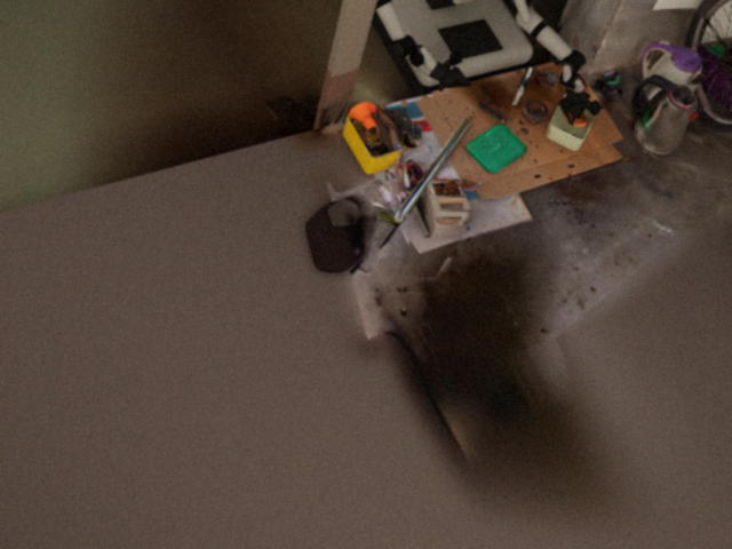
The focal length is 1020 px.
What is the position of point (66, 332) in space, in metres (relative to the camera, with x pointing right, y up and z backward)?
(-0.851, -0.164, -2.907)

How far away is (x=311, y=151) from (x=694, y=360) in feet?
4.633

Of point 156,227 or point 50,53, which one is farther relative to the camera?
point 50,53

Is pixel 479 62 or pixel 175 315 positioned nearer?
pixel 175 315

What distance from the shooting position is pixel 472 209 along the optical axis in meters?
3.391

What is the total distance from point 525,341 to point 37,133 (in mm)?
1733

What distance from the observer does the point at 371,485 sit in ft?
9.346

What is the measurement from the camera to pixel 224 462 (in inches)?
110.34

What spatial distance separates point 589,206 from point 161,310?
149.0cm

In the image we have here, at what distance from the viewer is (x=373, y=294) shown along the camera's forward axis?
10.364ft

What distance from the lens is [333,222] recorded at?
3228mm

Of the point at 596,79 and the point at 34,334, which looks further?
the point at 596,79

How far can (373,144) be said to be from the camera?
3362mm

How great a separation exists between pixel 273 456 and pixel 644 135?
178.4 cm

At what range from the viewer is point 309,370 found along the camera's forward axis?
2.990 metres

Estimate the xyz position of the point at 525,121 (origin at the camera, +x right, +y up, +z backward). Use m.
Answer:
(0.566, 0.542, -3.627)

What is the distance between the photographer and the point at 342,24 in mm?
3081
